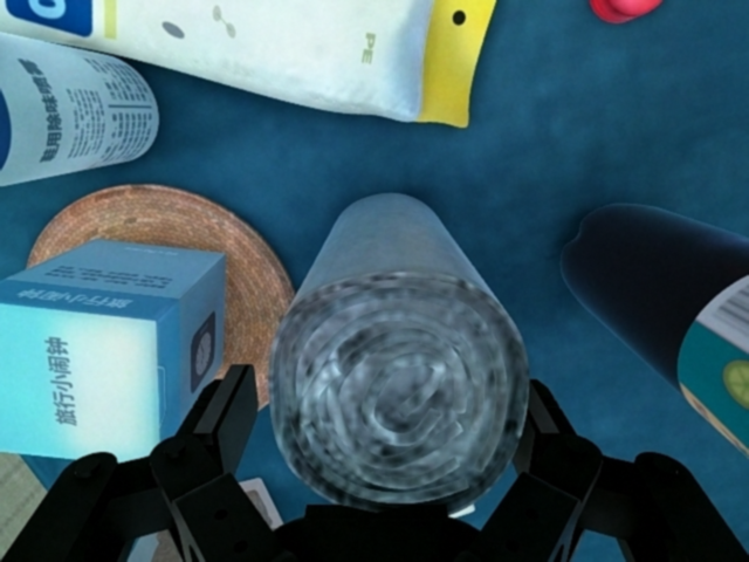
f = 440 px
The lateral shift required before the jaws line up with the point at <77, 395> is 4.6 inches left.
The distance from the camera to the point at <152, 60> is 7.1 inches.
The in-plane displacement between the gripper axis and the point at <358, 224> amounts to 0.3 inches left and 2.0 inches up.
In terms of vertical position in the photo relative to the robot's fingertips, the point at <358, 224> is further up.
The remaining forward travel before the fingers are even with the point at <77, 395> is 0.2 inches.
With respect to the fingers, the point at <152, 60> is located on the left.
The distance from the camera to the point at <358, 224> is 6.7 inches.
